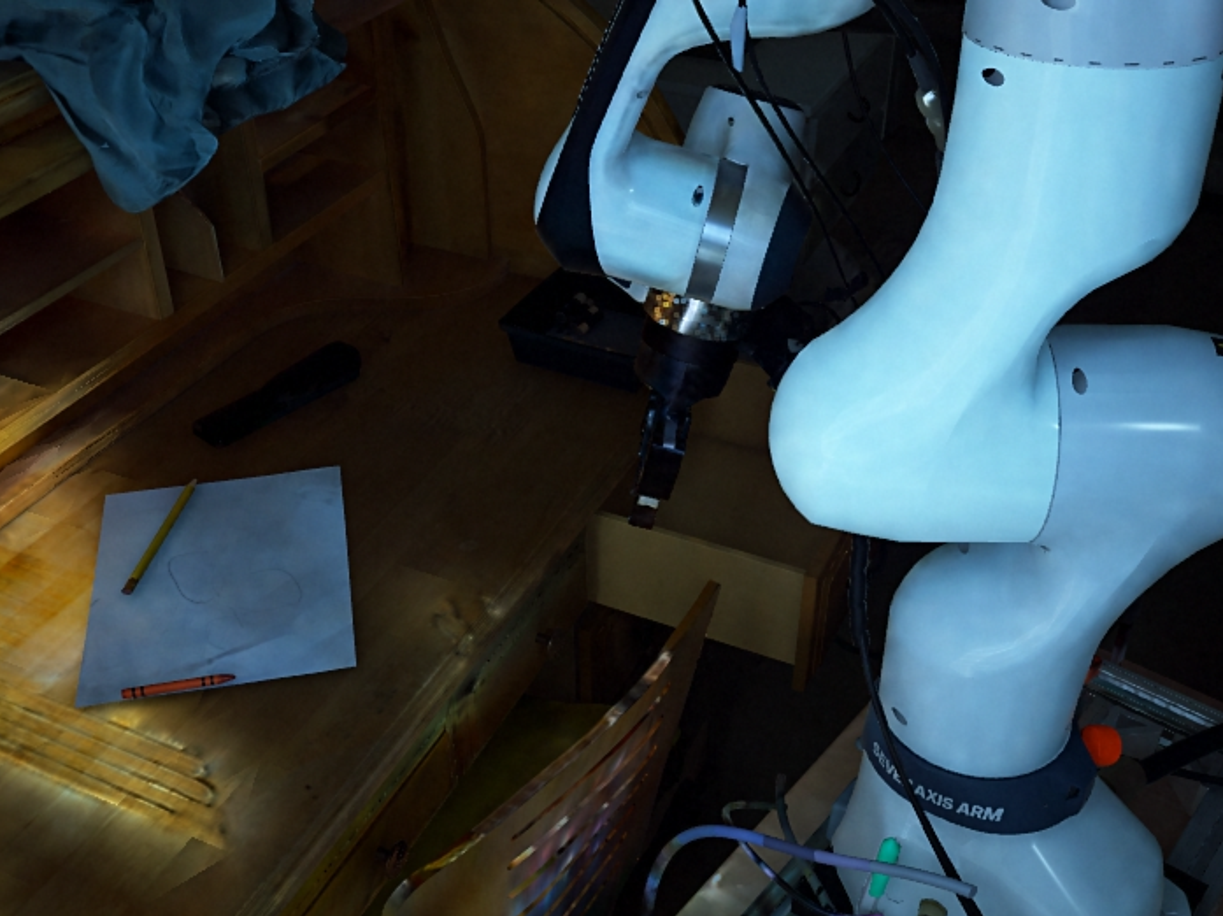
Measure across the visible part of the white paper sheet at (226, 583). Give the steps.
Physical size ≈ 21.5 cm
Edge pixels: (91, 601), (349, 568)
Apparent size = √((349 - 91)² + (601 - 568)²) = 260 px
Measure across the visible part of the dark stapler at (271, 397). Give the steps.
Physical size ≈ 18.8 cm
Edge pixels: (198, 436), (359, 352)
Apparent size = √((359 - 198)² + (436 - 352)²) = 182 px
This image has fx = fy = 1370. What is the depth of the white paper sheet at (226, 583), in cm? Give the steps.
Depth = focal length · physical size / apparent size = 1370 · 21.5 / 260 = 113.3 cm
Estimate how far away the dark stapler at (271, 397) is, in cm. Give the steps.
Depth = focal length · physical size / apparent size = 1370 · 18.8 / 182 = 141.5 cm
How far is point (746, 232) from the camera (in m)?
0.881
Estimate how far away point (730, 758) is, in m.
2.034
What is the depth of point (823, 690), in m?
2.146
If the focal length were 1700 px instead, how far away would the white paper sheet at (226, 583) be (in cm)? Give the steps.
Depth = focal length · physical size / apparent size = 1700 · 21.5 / 260 = 140.6 cm
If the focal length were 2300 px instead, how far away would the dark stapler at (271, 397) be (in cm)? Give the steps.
Depth = focal length · physical size / apparent size = 2300 · 18.8 / 182 = 237.6 cm
